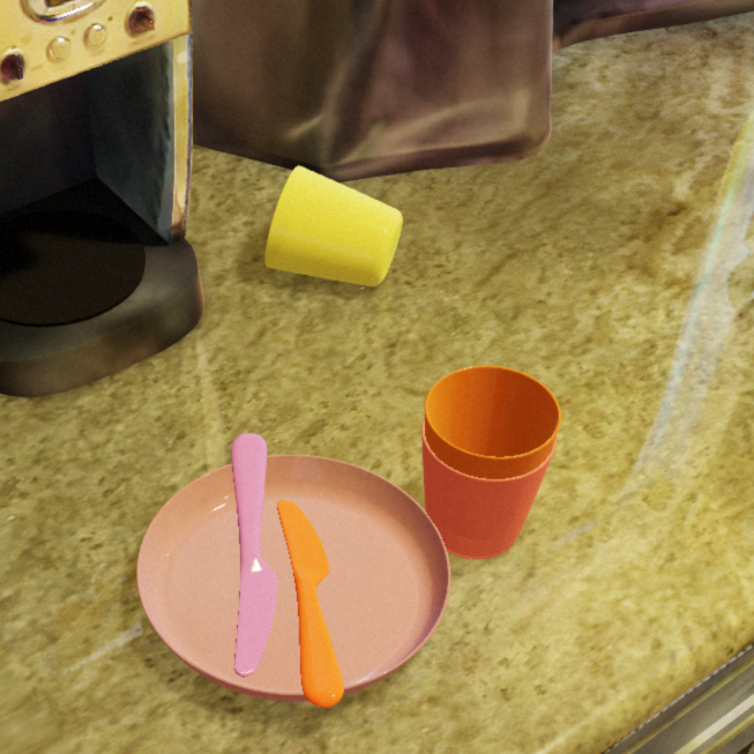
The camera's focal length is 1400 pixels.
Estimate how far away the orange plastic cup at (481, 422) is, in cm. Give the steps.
Physical span ≈ 7.7 cm
Edges: (425, 422), (561, 422)
Apparent span = 561 - 425 = 136 px
Distance = focal length * physical span / apparent span = 1400 * 7.7 / 136 = 79.3 cm
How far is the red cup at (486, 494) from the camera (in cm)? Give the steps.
Physical span ≈ 6.4 cm
Edges: (423, 485), (533, 501)
Apparent span = sqrt((533 - 423)^2 + (501 - 485)^2) = 111 px
Distance = focal length * physical span / apparent span = 1400 * 6.4 / 111 = 80.7 cm
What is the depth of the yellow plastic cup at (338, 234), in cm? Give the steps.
Physical span ≈ 9.2 cm
Edges: (275, 213), (394, 253)
Apparent span = sqrt((394 - 275)^2 + (253 - 213)^2) = 126 px
Distance = focal length * physical span / apparent span = 1400 * 9.2 / 126 = 102.2 cm
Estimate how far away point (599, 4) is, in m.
1.26
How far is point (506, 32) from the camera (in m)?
1.12
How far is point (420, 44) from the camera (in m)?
1.11
